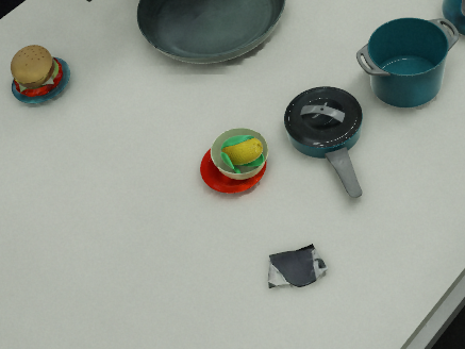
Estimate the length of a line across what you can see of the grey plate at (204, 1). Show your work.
Physical size ≈ 24.7 cm
Edges: (137, 8), (283, 8)
Size in the image = 283 - 137 = 146 px
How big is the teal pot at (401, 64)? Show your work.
Physical size ≈ 13.3 cm
Edges: (386, 104), (417, 18)
Size in the image = √((417 - 386)² + (104 - 18)²) = 91 px
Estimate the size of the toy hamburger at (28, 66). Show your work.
Physical size ≈ 6.7 cm
Edges: (16, 79), (46, 49)
Size in the image = √((46 - 16)² + (79 - 49)²) = 42 px
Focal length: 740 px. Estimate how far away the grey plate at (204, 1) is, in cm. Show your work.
Depth = focal length × physical size / size in the image = 740 × 24.7 / 146 = 125.2 cm
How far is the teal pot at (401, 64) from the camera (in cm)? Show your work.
Depth = focal length × physical size / size in the image = 740 × 13.3 / 91 = 108.2 cm
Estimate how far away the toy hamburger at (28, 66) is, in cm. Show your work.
Depth = focal length × physical size / size in the image = 740 × 6.7 / 42 = 118.0 cm
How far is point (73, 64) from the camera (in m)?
1.243
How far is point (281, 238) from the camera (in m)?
1.004
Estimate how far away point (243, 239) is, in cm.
101.0
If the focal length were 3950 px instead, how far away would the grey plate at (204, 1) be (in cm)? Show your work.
Depth = focal length × physical size / size in the image = 3950 × 24.7 / 146 = 668.3 cm
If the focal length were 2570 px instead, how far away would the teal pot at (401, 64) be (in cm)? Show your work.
Depth = focal length × physical size / size in the image = 2570 × 13.3 / 91 = 375.6 cm
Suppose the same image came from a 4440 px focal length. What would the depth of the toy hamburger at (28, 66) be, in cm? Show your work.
Depth = focal length × physical size / size in the image = 4440 × 6.7 / 42 = 708.3 cm
